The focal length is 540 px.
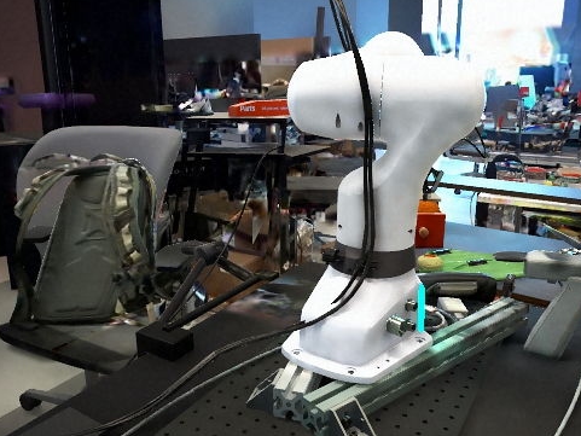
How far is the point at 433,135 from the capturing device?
26.22 inches

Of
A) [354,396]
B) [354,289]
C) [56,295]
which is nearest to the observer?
[354,396]

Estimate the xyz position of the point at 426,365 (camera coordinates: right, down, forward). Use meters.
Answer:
(0.184, 0.198, 0.725)

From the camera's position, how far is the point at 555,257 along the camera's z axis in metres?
0.820

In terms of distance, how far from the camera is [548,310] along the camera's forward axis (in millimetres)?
817

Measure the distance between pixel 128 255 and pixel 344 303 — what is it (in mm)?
1015

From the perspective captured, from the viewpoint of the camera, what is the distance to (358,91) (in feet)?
2.186

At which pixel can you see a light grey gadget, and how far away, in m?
(579, 288), 0.794 m

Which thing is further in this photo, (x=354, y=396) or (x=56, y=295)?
(x=56, y=295)

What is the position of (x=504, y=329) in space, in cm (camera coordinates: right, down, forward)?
(33.8, 17.6, 85.3)

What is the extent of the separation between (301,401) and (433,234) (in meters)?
0.833

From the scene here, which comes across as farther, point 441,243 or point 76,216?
point 76,216

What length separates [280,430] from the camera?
638 mm

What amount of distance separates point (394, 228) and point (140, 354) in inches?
17.54

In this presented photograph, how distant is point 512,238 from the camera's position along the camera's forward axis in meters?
1.464

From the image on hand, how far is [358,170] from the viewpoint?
732 millimetres

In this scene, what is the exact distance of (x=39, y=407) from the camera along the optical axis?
1.927 meters

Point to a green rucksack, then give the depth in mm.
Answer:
[100, 210], 1569 mm

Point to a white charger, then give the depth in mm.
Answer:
[447,302], 940 mm

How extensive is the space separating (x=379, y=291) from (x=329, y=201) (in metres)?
2.461
